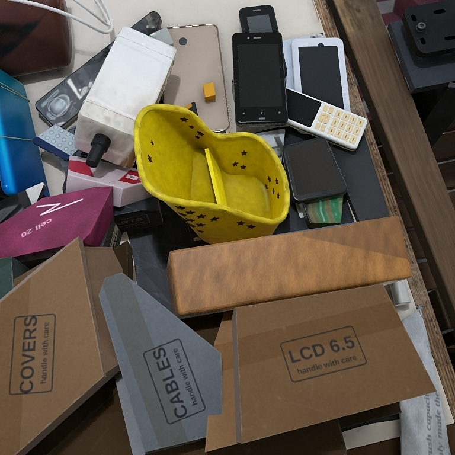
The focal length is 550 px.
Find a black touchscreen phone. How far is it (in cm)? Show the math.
Location: (252, 52)
Opposite edges: (233, 80), (284, 78)
Size in the image = √((284 - 233)² + (80 - 78)²) = 51 px
Physical size ≈ 6.1 cm
Depth = focal length · physical size / size in the image = 550 · 6.1 / 51 = 65.8 cm
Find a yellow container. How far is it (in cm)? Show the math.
Location: (203, 175)
Opposite edges: (135, 152), (288, 210)
Size in the image = √((288 - 135)² + (210 - 152)²) = 164 px
Physical size ≈ 16.8 cm
Depth = focal length · physical size / size in the image = 550 · 16.8 / 164 = 56.3 cm
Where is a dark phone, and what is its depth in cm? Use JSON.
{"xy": [316, 172], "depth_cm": 62.5}
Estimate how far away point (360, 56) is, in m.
0.730
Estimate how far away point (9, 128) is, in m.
0.612
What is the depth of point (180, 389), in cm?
46.8
